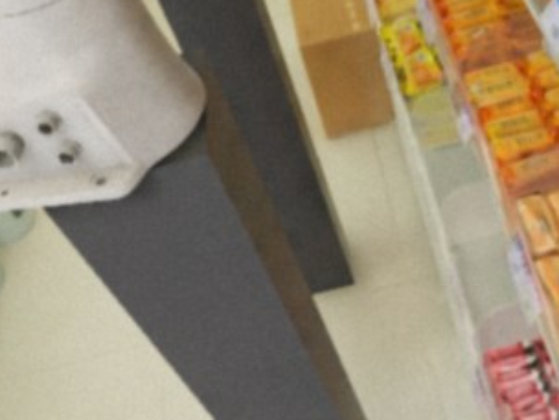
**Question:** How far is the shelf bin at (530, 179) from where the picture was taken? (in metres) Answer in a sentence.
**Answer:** From the lens, the shelf bin at (530, 179) is about 0.849 m away.

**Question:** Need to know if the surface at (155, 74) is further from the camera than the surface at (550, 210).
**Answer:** no

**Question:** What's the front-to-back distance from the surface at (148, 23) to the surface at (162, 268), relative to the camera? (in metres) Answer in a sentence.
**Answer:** The surface at (162, 268) is more remote from the camera than the surface at (148, 23) by 0.112 m.

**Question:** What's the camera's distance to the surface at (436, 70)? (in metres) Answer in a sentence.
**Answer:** From where the picture was taken, the surface at (436, 70) is about 1.406 m away.

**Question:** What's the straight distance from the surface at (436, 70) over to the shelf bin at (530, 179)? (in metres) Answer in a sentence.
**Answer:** Measured point to point, the surface at (436, 70) and the shelf bin at (530, 179) are 0.601 m apart.

